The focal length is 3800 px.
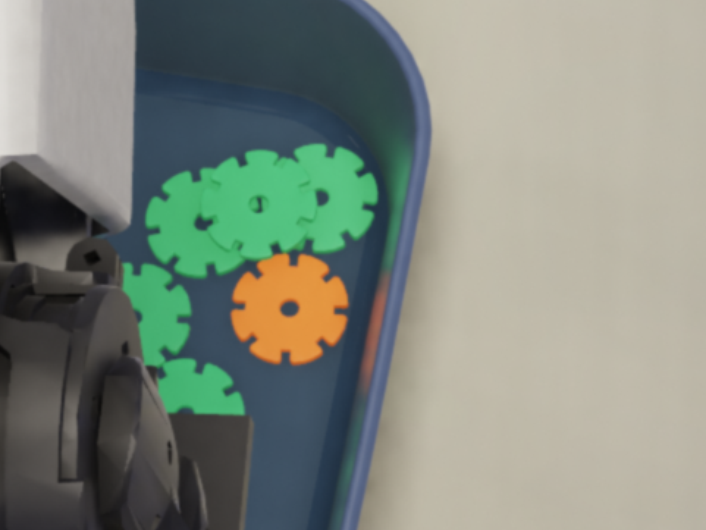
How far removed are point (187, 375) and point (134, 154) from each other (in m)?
0.07

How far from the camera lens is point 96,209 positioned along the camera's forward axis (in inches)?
29.39

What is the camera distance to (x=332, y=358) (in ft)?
3.48

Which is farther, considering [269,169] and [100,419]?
[269,169]

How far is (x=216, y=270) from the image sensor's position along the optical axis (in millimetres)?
1070

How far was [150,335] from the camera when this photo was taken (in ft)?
3.49

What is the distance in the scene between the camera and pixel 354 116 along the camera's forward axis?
1077 millimetres

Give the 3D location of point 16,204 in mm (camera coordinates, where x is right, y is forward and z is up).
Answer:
(-68, 769, 12)

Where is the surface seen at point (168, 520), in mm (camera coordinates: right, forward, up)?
(-36, 734, -49)

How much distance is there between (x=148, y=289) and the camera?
3.505 feet

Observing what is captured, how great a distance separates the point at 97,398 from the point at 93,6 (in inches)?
3.15

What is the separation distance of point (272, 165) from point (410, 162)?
0.07 metres

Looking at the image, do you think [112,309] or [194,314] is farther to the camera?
[194,314]

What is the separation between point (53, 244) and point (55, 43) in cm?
7.5

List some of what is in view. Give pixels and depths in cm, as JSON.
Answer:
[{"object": "green notched disc", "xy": [168, 244], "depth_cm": 107.3}, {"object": "orange block", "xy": [272, 288], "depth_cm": 106.6}, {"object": "dark blue storage box", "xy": [292, 84], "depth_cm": 108.3}]

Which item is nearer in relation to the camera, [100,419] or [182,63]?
[100,419]

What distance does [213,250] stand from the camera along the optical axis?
1072 mm

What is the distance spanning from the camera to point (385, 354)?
0.99m
